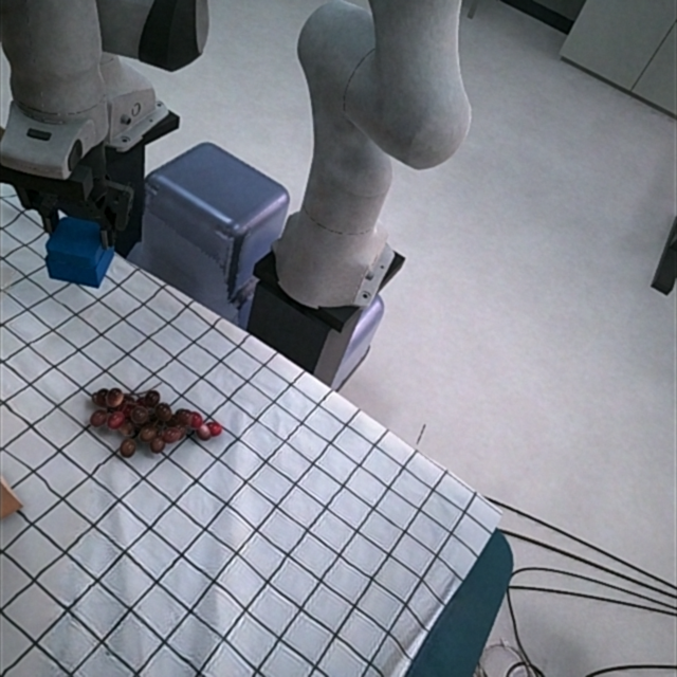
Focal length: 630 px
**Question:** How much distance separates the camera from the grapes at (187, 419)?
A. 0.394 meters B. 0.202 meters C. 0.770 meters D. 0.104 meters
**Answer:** C

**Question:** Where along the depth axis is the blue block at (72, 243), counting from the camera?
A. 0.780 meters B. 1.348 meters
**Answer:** A

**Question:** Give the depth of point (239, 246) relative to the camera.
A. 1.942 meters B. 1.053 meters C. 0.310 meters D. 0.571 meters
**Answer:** B

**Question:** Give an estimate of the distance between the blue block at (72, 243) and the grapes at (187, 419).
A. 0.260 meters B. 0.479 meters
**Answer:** A

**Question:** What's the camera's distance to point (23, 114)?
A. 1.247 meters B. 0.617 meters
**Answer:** B

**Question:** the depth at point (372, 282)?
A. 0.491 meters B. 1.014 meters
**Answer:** B

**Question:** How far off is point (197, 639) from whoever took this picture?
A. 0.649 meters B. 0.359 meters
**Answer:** A

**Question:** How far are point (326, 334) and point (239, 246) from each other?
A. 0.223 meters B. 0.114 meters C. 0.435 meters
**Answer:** A

